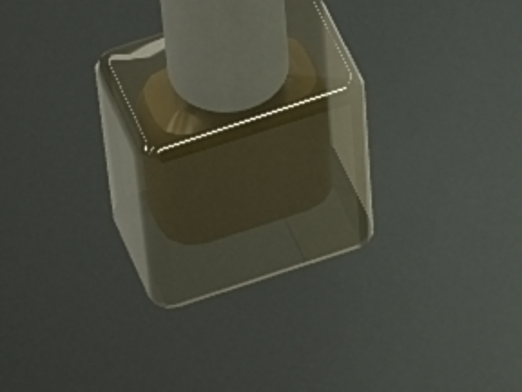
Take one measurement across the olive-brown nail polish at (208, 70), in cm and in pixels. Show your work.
Actual size ≈ 3.2 cm
Edges: (98, 84), (349, 53)
Size in the image = √((349 − 98)² + (84 − 53)²) = 253 px
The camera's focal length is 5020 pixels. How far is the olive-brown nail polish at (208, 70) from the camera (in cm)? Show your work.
Depth = focal length × actual size / size in the image = 5020 × 3.2 / 253 = 63.5 cm
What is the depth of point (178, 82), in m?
0.631
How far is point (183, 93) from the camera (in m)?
0.631
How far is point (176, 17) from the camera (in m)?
0.620
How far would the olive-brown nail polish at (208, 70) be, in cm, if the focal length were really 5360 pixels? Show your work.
Depth = focal length × actual size / size in the image = 5360 × 3.2 / 253 = 67.8 cm
